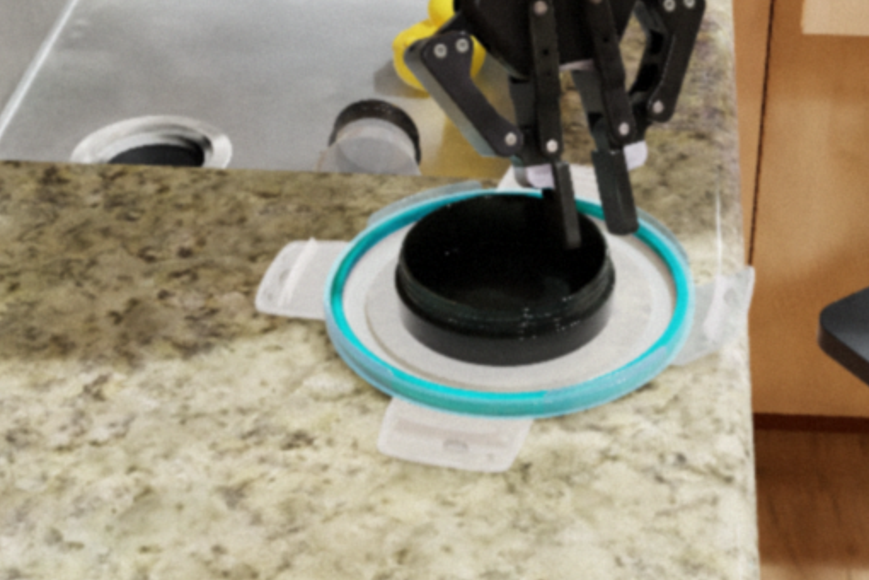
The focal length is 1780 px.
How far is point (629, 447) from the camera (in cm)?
71.4
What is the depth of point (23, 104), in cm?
123.2
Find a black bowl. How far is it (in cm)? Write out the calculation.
Position in the image: (479, 278)
Endpoints: (393, 280), (614, 280)
Span in pixels = 614 - 393 = 221 px
Physical span ≈ 9.5 cm
Distance from the camera = focal length * physical span / span in pixels = 1780 * 9.5 / 221 = 76.5 cm
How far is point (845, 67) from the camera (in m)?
1.655
